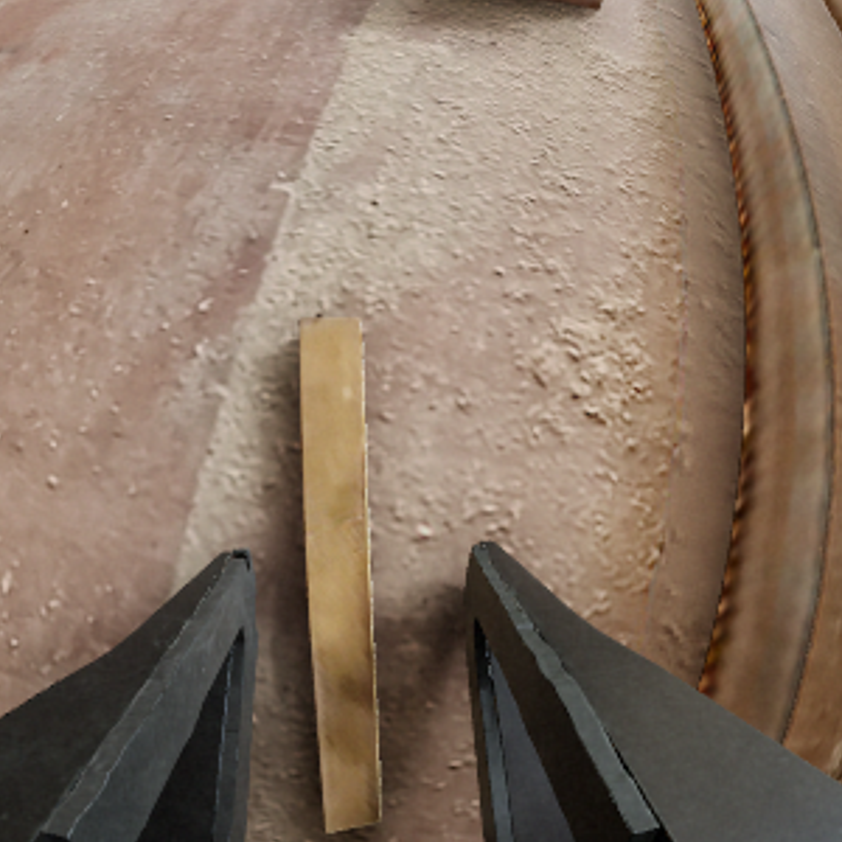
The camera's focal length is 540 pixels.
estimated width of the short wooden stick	1 centimetre
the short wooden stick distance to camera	10 centimetres
